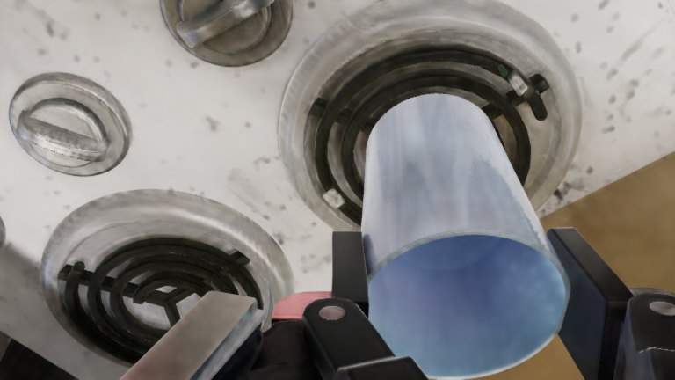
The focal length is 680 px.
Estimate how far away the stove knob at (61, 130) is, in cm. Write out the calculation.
Real span ~ 3.9 cm
Endpoints: (21, 110), (107, 153)
Span in the image = sqrt((107 - 21)**2 + (153 - 110)**2) = 96 px
Depth = focal length * real span / span in the image = 680 * 3.9 / 96 = 27.6 cm
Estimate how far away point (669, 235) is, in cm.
28.9
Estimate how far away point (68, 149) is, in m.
0.292
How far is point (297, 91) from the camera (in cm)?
28.6
